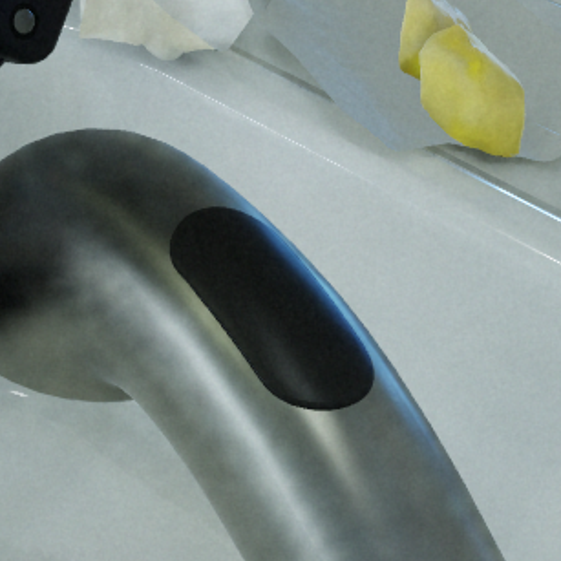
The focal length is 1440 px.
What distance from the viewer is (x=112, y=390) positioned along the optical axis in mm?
247

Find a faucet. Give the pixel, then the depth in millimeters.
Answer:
(167, 243), 219 millimeters

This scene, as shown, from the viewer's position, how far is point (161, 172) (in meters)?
0.23

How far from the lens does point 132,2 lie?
58.7cm

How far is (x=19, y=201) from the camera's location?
241 mm

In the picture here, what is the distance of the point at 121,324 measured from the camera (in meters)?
0.22

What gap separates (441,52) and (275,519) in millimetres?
451

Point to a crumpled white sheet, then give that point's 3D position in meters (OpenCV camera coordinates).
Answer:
(178, 4), at (-0.046, -0.124, 0.656)

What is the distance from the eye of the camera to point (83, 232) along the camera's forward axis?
0.749ft

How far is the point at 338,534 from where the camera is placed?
0.19 meters

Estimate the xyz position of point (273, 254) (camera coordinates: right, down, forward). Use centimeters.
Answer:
(-0.1, -0.4, 21.7)

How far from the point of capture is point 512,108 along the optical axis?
24.10 inches

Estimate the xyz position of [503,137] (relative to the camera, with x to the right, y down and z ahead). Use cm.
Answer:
(9.5, -6.1, 61.8)
